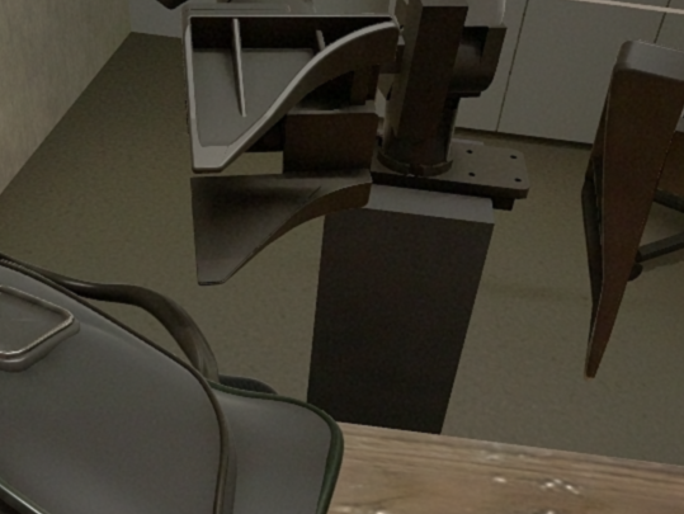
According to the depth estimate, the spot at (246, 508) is 10.9 inches from the camera.
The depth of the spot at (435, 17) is 16.7 inches.
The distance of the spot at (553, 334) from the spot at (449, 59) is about 60.5 inches.
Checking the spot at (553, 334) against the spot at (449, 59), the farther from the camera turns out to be the spot at (553, 334).
